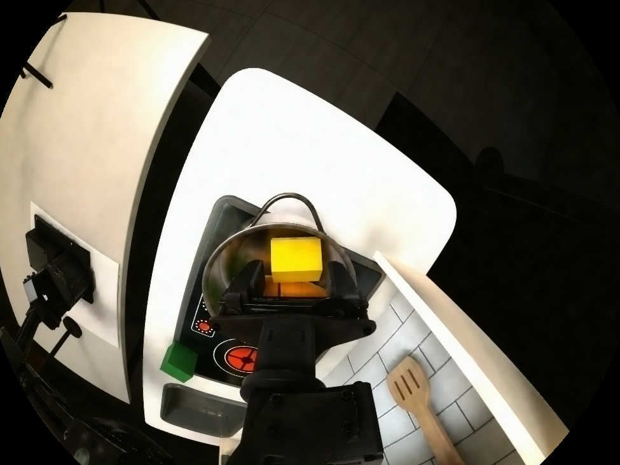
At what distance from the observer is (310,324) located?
11.4 centimetres

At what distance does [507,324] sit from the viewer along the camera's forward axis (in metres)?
0.553

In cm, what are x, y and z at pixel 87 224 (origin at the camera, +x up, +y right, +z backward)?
(1.3, -40.9, -27.4)

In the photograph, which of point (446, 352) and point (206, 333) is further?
point (206, 333)

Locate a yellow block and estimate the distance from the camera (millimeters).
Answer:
[306, 263], 176 millimeters

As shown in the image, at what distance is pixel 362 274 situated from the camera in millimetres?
237

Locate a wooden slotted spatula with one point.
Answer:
(410, 393)

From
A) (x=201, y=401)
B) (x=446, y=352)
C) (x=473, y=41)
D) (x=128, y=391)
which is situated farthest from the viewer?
(x=473, y=41)

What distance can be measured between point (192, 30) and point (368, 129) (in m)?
0.303

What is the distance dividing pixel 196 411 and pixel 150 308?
0.398m

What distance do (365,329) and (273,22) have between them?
87.6 cm

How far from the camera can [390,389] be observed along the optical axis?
17.4cm

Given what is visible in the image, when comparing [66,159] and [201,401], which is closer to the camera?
[66,159]

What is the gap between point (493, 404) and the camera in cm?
6.2

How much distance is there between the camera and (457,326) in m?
0.131

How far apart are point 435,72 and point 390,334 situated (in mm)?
962

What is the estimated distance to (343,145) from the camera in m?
0.189

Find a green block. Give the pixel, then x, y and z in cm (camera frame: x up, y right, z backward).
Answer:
[180,369], at (-16.5, -15.5, -20.6)

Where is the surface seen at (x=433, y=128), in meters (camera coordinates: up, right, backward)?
(0.408, 0.485, -0.734)

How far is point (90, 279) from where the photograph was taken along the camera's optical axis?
29.6 centimetres
